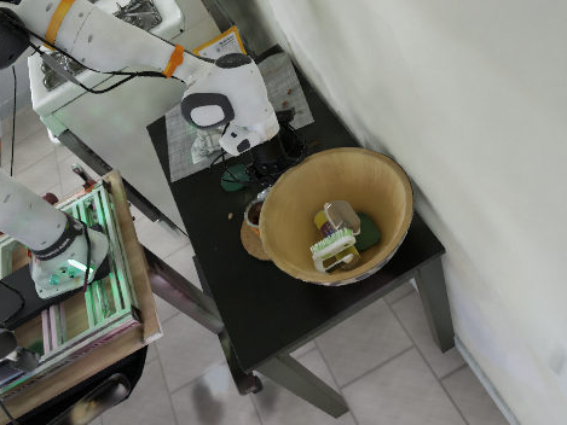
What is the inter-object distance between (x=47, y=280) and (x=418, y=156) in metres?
0.967

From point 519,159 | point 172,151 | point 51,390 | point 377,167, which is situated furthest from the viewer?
point 172,151

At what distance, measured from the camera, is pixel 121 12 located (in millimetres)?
1653

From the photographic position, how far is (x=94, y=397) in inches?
42.85

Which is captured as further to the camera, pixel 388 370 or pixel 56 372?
pixel 388 370

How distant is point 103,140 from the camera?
5.433ft

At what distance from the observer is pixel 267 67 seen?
1.467 m

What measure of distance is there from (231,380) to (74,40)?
52.72 inches

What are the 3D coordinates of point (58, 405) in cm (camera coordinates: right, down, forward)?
(-60.5, 51.9, 127.3)

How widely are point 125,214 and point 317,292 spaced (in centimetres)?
66.7

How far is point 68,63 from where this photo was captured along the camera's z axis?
4.989ft

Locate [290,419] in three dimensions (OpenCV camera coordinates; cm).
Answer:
(2.5, 71.9, 163.2)

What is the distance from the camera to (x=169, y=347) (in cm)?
194.9

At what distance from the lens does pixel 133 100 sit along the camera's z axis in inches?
62.72

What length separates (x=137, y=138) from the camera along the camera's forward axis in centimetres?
170.3

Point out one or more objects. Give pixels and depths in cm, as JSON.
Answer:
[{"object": "wooden bowl", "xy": [301, 184], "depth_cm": 104.3}, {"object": "white green scrub brush", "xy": [335, 243], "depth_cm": 94.3}]

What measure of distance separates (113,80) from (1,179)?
676 mm

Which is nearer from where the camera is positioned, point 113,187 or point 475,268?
point 475,268
